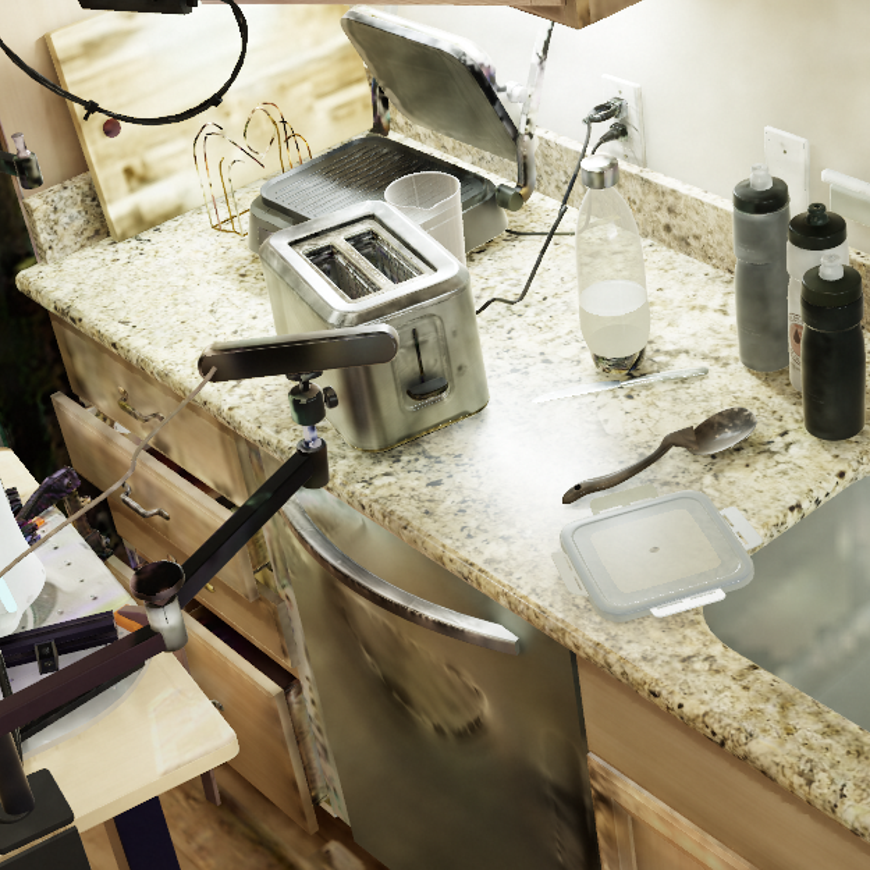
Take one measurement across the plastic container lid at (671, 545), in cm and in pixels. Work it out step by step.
Actual size ≈ 21.7 cm
Endpoints: (560, 576), (749, 524)
Apparent size = √((749 − 560)² + (576 − 524)²) = 196 px
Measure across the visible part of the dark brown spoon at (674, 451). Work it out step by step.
Actual size ≈ 25.3 cm
Endpoints: (562, 500), (755, 416)
Apparent size = √((755 − 562)² + (500 − 416)²) = 210 px
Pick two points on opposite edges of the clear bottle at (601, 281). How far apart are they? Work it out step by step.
Actual size ≈ 8.2 cm
Endpoints: (577, 283), (645, 278)
Apparent size = √((645 − 577)² + (283 − 278)²) = 68 px
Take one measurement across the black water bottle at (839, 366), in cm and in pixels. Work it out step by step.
Actual size ≈ 7.2 cm
Endpoints: (800, 366), (865, 366)
Apparent size = 865 − 800 = 65 px
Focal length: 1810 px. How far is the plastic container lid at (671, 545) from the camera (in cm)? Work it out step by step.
Distance = focal length × actual size ÷ apparent size = 1810 × 21.7 ÷ 196 = 200.4 cm
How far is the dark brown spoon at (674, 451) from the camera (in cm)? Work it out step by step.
Distance = focal length × actual size ÷ apparent size = 1810 × 25.3 ÷ 210 = 218.1 cm
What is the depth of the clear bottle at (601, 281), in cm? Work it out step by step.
Distance = focal length × actual size ÷ apparent size = 1810 × 8.2 ÷ 68 = 218.3 cm
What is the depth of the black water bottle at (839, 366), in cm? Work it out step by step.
Distance = focal length × actual size ÷ apparent size = 1810 × 7.2 ÷ 65 = 200.5 cm
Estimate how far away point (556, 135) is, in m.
2.592
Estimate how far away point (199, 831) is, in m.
2.931
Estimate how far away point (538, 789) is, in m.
2.164
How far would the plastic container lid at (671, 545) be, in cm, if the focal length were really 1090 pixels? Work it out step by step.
Distance = focal length × actual size ÷ apparent size = 1090 × 21.7 ÷ 196 = 120.7 cm
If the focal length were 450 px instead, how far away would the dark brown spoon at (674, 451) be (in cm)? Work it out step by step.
Distance = focal length × actual size ÷ apparent size = 450 × 25.3 ÷ 210 = 54.2 cm
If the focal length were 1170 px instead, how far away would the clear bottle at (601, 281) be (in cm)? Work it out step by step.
Distance = focal length × actual size ÷ apparent size = 1170 × 8.2 ÷ 68 = 141.1 cm
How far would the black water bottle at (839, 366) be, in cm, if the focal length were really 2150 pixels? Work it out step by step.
Distance = focal length × actual size ÷ apparent size = 2150 × 7.2 ÷ 65 = 238.2 cm
